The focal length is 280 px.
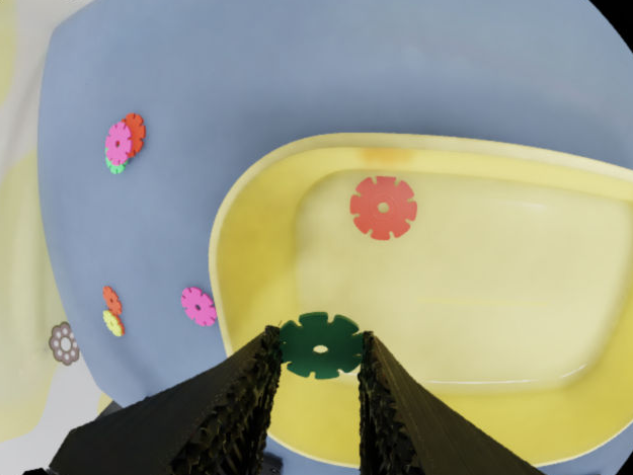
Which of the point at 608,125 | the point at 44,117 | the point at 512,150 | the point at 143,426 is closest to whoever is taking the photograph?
the point at 143,426

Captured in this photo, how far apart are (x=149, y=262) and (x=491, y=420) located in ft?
0.90

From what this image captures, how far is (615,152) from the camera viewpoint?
0.289 ft

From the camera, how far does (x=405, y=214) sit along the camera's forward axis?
0.13 metres

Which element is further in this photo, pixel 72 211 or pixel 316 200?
pixel 72 211

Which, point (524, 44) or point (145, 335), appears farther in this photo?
point (145, 335)

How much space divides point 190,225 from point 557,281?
0.23m

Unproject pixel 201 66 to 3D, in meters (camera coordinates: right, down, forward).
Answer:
(-0.072, -0.105, 0.142)

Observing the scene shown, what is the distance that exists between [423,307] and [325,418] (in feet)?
0.29

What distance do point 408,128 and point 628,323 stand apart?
19.0 cm

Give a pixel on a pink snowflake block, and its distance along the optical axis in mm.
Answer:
[120,159], 171 mm

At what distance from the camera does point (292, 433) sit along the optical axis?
5.18 inches

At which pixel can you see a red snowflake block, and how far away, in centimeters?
(138, 121), 16.3 centimeters

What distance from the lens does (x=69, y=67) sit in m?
0.18

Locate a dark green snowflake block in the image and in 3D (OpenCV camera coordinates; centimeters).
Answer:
[317,322], at (0.0, 2.8, 9.0)

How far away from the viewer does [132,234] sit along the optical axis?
199 mm

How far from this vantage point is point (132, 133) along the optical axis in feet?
0.55

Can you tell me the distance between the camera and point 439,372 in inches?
6.12

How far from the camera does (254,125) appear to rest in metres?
0.14

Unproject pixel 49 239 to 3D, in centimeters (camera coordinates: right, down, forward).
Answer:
(-37.3, 0.2, 26.7)
